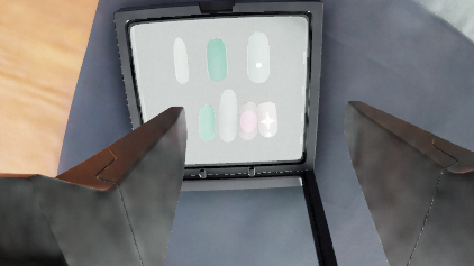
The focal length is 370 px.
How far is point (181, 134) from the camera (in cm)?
10.2
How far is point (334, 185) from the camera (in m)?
0.21
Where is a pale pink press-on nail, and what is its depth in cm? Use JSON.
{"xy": [265, 117], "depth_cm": 17.5}
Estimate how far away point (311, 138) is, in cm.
18.4
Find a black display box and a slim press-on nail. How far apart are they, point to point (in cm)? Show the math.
Black display box: pixel (270, 237), depth: about 15.9 cm
Slim press-on nail: pixel (179, 60), depth: about 16.0 cm
Difference across the image: about 8.9 cm
Depth difference = 16.0 - 15.9 = 0.1 cm
Straight-line distance = sqrt(difference across the image^2 + depth difference^2) = sqrt(8.9^2 + 0.1^2) = 8.9 cm
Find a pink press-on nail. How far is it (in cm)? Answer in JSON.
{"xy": [249, 116], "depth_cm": 17.4}
